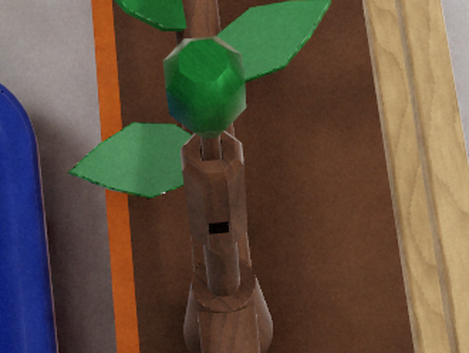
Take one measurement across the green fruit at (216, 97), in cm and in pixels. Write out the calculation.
Real span: about 1.5 cm
Edge pixels: (167, 102), (245, 95)
Span in the image = sqrt((245 - 167)^2 + (102 - 95)^2) = 78 px
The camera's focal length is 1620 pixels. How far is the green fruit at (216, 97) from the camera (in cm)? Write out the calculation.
Depth = focal length * real span / span in the image = 1620 * 1.5 / 78 = 31.2 cm
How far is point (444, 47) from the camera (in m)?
0.32
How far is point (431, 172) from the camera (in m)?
0.30
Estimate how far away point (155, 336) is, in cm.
43.3
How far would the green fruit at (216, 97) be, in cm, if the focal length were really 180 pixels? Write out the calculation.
Depth = focal length * real span / span in the image = 180 * 1.5 / 78 = 3.5 cm
